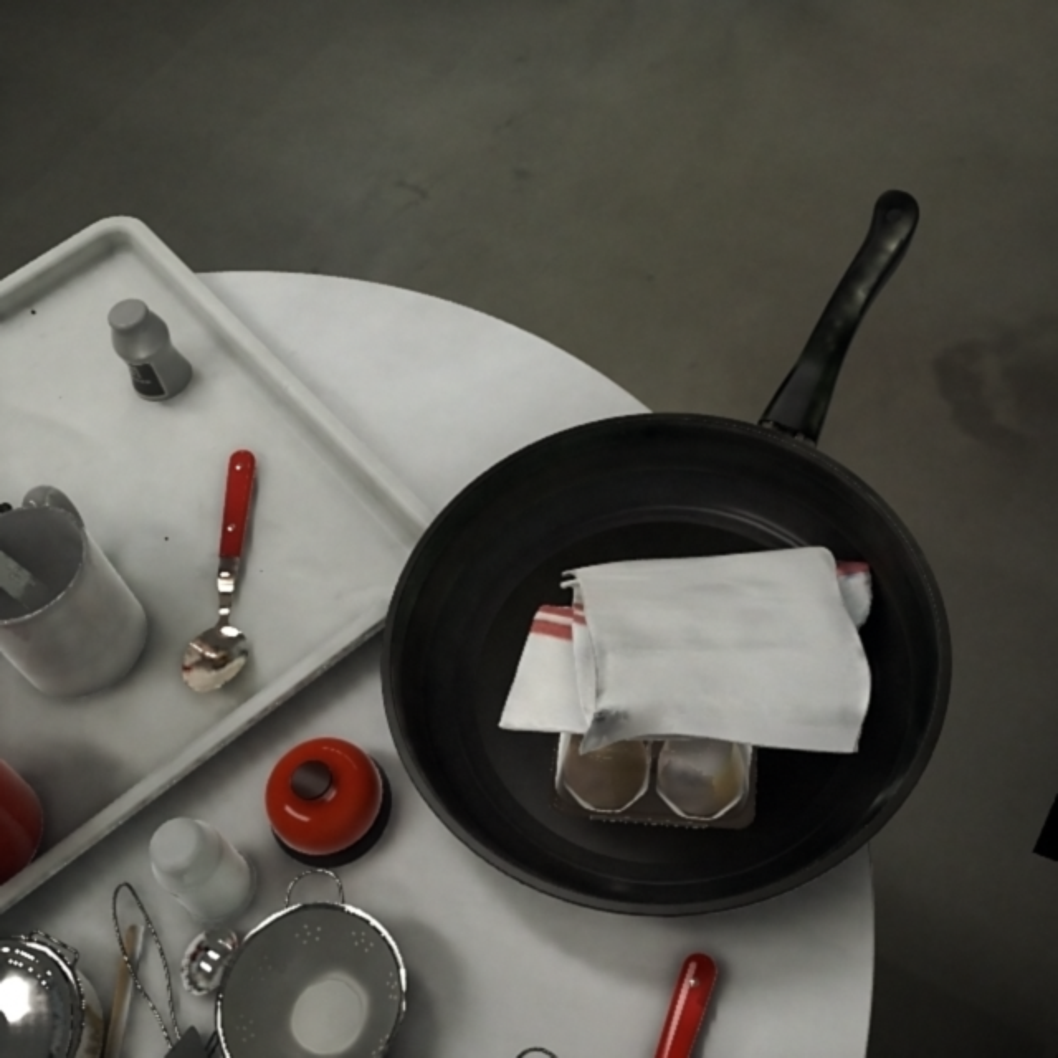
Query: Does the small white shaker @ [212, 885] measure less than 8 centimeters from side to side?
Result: Yep.
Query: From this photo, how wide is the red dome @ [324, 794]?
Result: About 7 centimeters.
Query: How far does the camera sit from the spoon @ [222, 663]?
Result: About 79 centimeters.
